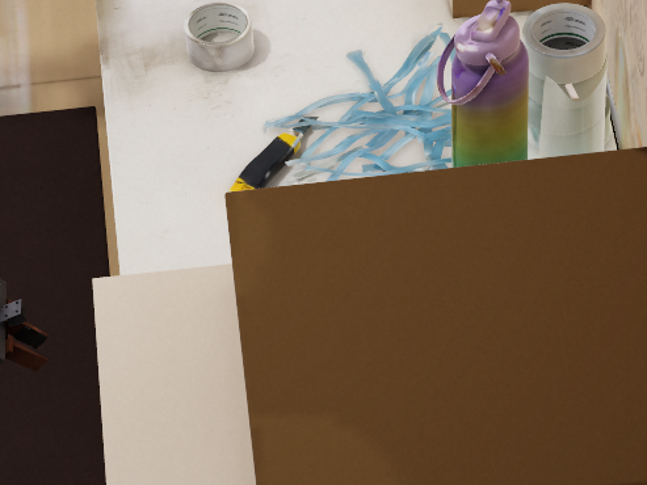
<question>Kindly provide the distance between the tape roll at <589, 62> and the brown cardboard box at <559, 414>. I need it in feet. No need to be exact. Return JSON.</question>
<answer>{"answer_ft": 3}</answer>
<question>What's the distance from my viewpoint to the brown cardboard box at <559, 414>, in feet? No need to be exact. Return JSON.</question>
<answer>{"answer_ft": 12}</answer>
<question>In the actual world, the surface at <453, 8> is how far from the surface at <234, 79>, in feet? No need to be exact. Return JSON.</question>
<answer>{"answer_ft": 1}</answer>
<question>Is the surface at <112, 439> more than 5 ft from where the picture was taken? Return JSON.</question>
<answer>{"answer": true}</answer>
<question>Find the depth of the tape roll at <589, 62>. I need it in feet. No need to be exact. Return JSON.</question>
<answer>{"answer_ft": 14}</answer>
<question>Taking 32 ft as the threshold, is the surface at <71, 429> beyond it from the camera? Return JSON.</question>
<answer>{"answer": false}</answer>
